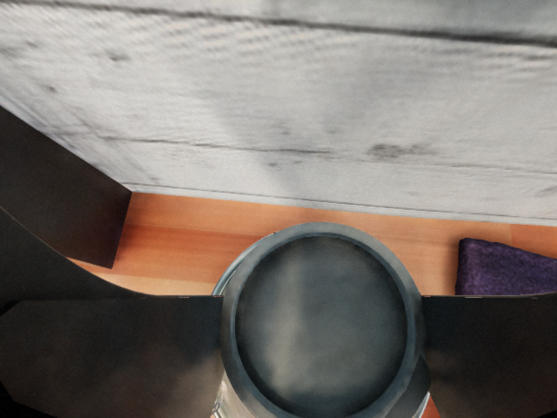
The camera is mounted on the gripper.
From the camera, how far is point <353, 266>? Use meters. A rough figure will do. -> approximately 0.10 m
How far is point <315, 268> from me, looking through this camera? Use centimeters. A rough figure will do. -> approximately 10 cm
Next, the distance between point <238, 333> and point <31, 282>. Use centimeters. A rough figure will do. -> approximately 8 cm
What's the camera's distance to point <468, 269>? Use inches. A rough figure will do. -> approximately 6 in
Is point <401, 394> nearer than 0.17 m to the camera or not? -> yes
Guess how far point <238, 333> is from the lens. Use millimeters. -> approximately 100 mm
